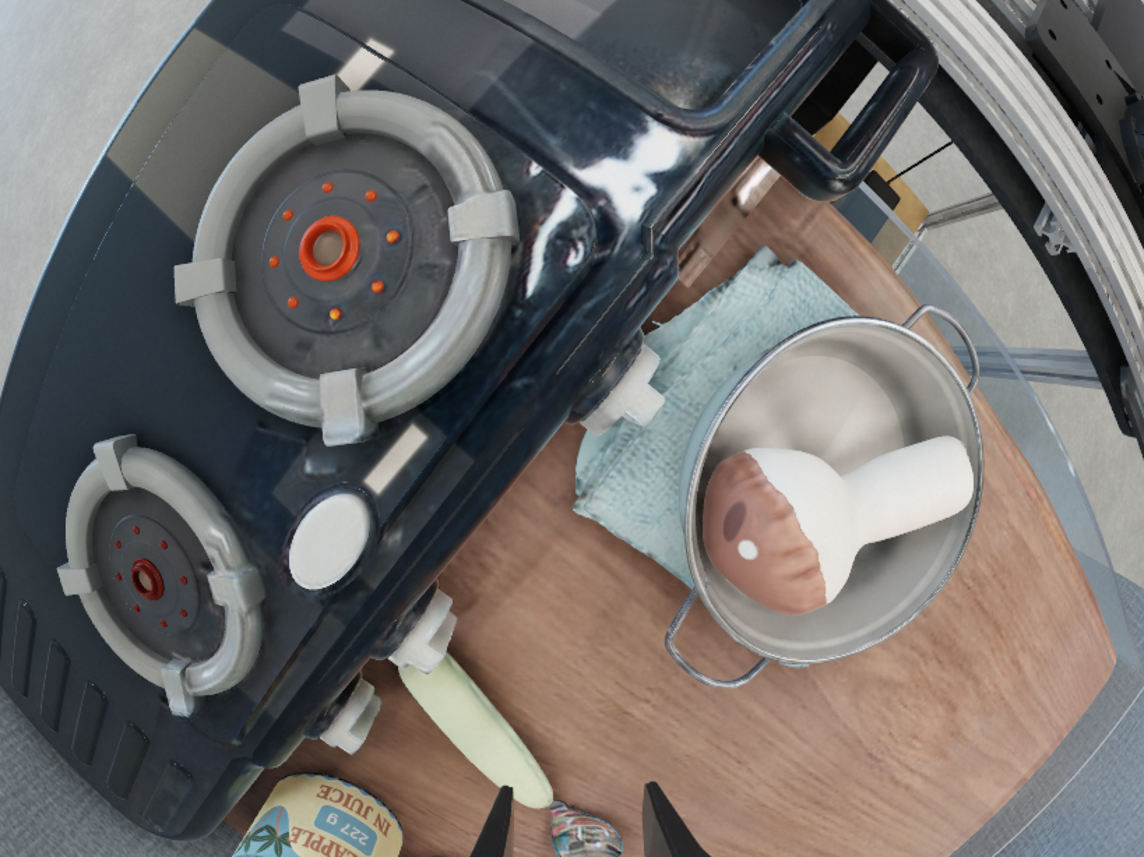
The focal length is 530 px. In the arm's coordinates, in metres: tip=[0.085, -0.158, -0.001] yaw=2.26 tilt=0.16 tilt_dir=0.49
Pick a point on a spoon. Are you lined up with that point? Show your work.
Spoon: pixel (490, 750)
Going straight down, the gripper lands at: (573, 666)
Error right in the picture ≈ -0.029 m
Error up in the picture ≈ -0.028 m
Picture right, in the arm's axes = (cos(yaw), sin(yaw)) = (cos(2.26), sin(2.26)) = (-0.636, 0.772)
Picture up, in the arm's axes = (-sin(yaw), cos(yaw)) = (-0.772, -0.636)
Move = error right × picture right + error up × picture up = -0.029 × (-0.636, 0.772) + (-0.028) × (-0.772, -0.636) = (0.040, -0.005) m
New position = tip + move = (0.085, -0.158) + (0.040, -0.005) = (0.125, -0.163) m
Length of the move = √(0.040² + (-0.005)²) = 0.040 m
Lined up (within 0.02 m)? 0.040 ≥ 0.02, so no
